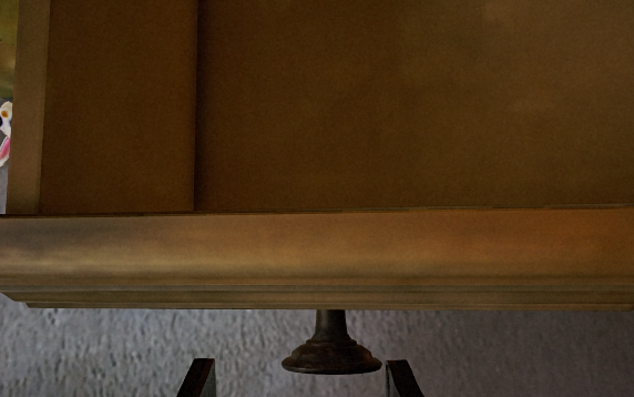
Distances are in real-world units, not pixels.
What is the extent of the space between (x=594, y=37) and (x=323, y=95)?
0.371 feet

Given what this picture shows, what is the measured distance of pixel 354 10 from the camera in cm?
25.9

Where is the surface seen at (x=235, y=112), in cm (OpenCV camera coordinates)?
(-3.5, -3.7, 25.9)

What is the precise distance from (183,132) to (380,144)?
0.268 ft

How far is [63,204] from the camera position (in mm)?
151

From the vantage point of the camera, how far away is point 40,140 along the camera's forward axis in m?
0.14

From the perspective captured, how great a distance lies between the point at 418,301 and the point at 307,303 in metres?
0.03

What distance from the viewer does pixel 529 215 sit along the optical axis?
11.4 centimetres

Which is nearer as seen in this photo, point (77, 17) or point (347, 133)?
point (77, 17)

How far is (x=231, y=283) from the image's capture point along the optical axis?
0.425 feet

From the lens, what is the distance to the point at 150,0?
21.1 cm

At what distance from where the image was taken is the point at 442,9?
25.5 cm

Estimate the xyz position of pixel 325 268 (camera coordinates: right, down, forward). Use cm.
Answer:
(0.2, 1.4, 11.7)

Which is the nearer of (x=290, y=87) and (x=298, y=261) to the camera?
(x=298, y=261)

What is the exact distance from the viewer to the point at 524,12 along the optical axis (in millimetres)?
251

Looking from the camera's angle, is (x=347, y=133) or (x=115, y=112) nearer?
(x=115, y=112)

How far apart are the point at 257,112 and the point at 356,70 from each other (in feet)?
0.15

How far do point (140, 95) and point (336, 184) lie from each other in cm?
8.9

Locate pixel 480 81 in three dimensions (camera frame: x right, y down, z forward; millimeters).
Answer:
(68, -48, 249)

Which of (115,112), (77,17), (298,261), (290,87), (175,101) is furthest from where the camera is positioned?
(290,87)

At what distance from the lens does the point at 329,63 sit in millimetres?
257

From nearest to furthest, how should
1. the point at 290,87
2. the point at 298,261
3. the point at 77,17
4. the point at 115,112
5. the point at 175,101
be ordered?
1. the point at 298,261
2. the point at 77,17
3. the point at 115,112
4. the point at 175,101
5. the point at 290,87

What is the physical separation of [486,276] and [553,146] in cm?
14.6
